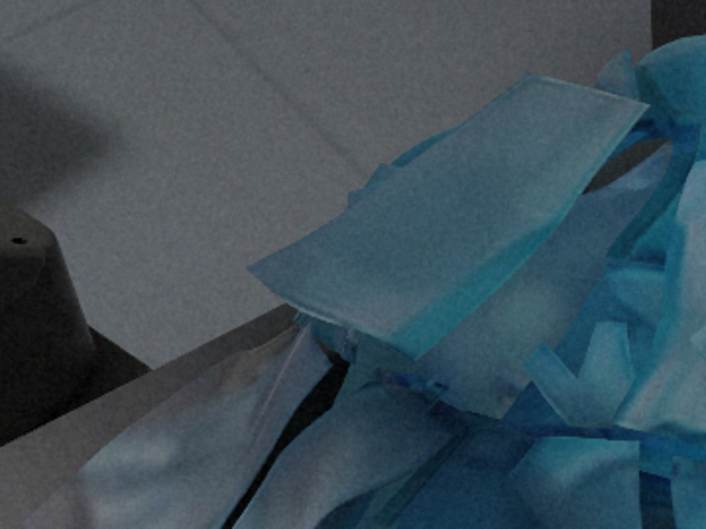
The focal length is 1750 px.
| the spot at pixel (618,413) ↔ the spot at pixel (297,280) distance (centimeters) | 8.0 |
| estimated 3D distance, the spot at pixel (445,368) to the spot at pixel (56,244) (centimeters) | 70.0 |
| further back: the spot at pixel (56,244) or the spot at pixel (396,329) | spot at pixel (56,244) |
| farther target (the spot at pixel (445,368), the spot at pixel (618,413)) | spot at pixel (445,368) |
| the spot at pixel (295,470) to the spot at pixel (396,329) straight line (centimeters) | 5.1 |
| the spot at pixel (295,470) depth estimate (centimeters) | 40.2 |
| the spot at pixel (297,280) distance to camera (centimeters) | 38.2 |
